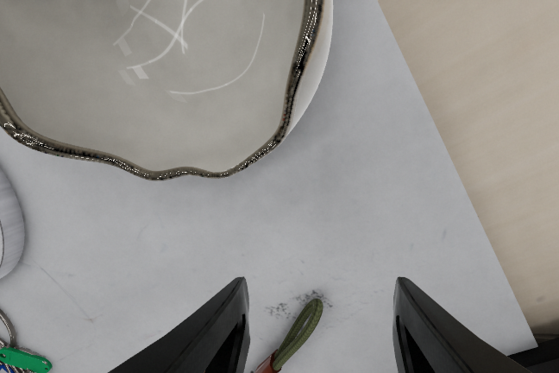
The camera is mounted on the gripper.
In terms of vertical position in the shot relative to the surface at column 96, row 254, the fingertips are further down.
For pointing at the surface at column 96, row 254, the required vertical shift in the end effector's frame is down.
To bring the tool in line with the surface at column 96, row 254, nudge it left.
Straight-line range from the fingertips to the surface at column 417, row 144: 0.111 meters.
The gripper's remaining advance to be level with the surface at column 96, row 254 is 0.101 meters.
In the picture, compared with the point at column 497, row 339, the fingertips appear higher.
